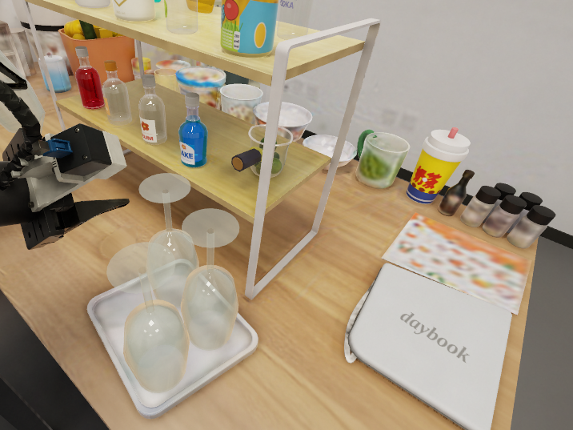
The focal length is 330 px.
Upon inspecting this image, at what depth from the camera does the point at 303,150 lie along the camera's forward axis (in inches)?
22.09

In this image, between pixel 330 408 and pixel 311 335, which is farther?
pixel 311 335

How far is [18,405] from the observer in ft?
2.291

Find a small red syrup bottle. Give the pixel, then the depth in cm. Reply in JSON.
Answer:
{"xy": [87, 79], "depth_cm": 53.3}

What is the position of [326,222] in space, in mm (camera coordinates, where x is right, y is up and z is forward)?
(76, -15, 696)

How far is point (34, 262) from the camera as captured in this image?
0.494m

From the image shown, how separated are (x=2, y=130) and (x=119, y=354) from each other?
762 millimetres

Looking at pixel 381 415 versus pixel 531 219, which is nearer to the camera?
pixel 381 415

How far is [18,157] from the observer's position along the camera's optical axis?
0.708 feet

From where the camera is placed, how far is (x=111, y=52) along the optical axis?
0.984m

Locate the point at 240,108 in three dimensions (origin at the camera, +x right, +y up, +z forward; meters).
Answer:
(-0.131, 0.291, 0.891)

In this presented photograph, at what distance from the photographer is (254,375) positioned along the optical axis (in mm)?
431

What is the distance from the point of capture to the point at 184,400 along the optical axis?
0.390 m

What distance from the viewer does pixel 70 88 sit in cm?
100.6

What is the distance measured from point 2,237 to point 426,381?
70.7 cm

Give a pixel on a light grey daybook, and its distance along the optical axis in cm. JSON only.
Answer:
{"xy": [461, 372], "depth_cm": 47.9}

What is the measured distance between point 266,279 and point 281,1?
39.4 centimetres

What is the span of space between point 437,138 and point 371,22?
0.377 meters

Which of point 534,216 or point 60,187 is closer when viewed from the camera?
point 60,187

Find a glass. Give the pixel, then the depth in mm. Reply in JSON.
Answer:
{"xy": [162, 363], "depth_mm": 335}
